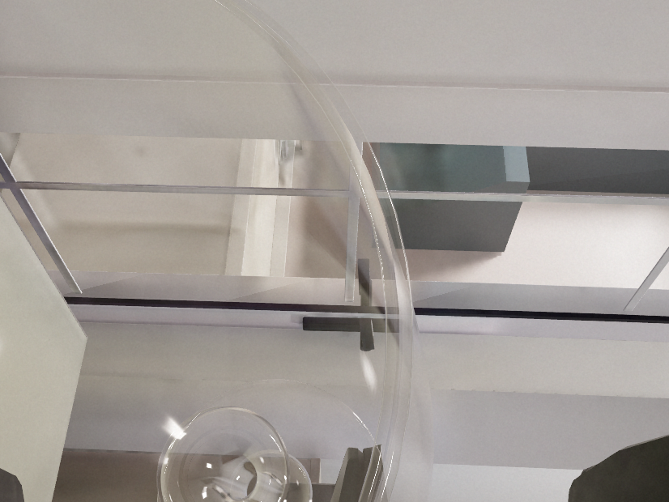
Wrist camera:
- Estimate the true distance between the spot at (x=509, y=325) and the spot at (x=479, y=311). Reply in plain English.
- About 0.07 m.
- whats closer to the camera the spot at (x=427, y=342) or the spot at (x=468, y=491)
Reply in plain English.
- That would be the spot at (x=427, y=342).
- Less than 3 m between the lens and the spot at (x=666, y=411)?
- yes
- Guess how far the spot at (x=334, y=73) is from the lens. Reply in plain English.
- The spot at (x=334, y=73) sits about 0.54 m away.
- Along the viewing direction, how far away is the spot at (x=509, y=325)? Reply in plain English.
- Somewhere near 1.37 m.
